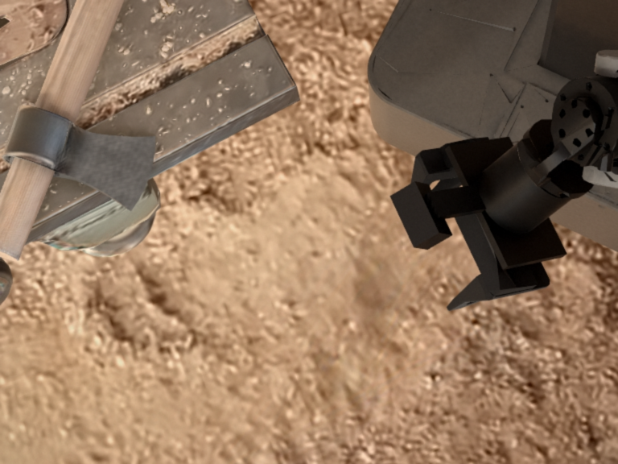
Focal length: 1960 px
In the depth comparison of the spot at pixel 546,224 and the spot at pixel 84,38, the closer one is the spot at pixel 546,224.
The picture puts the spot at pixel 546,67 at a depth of 2.40 m.
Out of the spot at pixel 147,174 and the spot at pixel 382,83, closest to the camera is the spot at pixel 147,174.
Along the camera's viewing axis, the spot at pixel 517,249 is 1.44 m out.
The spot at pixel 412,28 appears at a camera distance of 2.42 m.
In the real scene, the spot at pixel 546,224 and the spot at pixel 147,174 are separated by 0.41 m, point to point.
